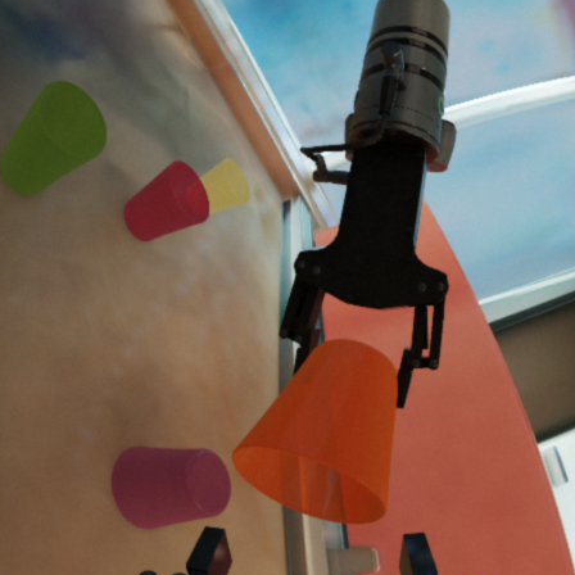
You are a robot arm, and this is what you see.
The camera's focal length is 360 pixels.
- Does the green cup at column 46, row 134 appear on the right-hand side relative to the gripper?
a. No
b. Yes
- a
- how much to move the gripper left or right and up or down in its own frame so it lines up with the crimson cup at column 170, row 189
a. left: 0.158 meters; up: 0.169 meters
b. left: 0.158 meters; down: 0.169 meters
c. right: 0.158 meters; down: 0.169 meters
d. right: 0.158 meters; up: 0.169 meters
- a
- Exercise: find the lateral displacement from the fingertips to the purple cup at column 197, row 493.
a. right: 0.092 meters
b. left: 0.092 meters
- b
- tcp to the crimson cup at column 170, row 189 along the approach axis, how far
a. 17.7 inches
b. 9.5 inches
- b
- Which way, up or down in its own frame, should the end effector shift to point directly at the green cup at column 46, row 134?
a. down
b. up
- b
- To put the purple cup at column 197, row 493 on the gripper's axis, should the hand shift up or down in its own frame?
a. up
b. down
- b
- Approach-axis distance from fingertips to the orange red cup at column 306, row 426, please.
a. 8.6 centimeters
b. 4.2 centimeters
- b
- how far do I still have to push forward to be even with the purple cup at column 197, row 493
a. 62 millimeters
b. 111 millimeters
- b
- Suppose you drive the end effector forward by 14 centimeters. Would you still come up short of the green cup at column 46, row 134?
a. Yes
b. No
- b
